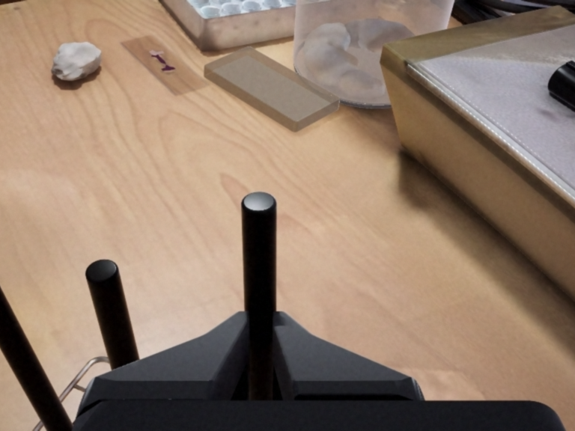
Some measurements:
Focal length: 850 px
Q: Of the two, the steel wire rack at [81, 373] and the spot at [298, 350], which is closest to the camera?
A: spot at [298, 350]
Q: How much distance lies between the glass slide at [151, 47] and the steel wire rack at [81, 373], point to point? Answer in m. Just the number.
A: 0.331
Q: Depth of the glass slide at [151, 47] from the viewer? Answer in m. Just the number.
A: 0.586
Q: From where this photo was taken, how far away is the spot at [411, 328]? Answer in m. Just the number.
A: 0.412
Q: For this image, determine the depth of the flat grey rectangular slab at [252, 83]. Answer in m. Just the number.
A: 0.548
